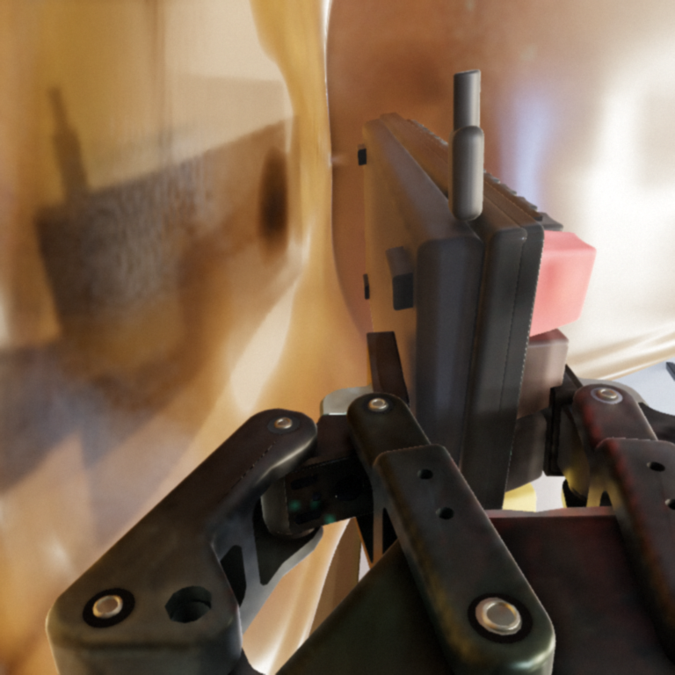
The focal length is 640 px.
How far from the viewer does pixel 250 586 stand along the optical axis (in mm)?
108

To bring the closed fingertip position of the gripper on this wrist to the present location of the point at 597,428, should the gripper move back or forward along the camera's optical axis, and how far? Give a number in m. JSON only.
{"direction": "back", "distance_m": 0.058}

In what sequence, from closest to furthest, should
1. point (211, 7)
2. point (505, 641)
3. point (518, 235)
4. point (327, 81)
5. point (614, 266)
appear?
point (505, 641), point (518, 235), point (211, 7), point (327, 81), point (614, 266)

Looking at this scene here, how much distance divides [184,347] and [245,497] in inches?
5.91

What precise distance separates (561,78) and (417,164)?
392mm

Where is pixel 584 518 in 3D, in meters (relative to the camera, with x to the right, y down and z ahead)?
(0.037, 0.027, 0.096)

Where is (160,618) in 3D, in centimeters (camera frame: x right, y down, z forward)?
(-2.2, 3.4, 7.8)

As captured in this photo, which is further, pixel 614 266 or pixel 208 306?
pixel 614 266

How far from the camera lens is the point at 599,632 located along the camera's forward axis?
7.7 centimetres

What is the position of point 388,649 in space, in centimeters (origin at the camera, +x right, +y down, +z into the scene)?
(0.6, 3.7, 7.6)

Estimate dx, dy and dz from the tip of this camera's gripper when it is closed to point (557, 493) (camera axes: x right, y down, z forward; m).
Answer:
(0.315, 0.238, 0.836)

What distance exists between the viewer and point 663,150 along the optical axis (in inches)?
22.44

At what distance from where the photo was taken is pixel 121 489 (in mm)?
211

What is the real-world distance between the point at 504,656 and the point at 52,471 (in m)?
0.149

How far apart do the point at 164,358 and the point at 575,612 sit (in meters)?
0.178

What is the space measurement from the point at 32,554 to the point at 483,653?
0.151 m

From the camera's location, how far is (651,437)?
0.111 metres

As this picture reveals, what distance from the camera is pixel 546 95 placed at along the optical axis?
53.9cm

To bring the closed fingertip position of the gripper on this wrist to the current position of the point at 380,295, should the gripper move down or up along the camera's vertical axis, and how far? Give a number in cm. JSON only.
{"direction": "up", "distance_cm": 2.4}

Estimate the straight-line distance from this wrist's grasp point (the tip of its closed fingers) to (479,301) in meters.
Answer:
0.047

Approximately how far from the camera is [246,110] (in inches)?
12.30

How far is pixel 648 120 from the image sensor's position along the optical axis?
1.834ft

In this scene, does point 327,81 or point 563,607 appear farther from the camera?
point 327,81

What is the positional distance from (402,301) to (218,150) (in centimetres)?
16.2

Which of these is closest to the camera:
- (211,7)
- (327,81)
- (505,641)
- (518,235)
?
(505,641)

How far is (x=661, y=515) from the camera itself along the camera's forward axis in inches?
3.40

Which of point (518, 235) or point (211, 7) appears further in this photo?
point (211, 7)
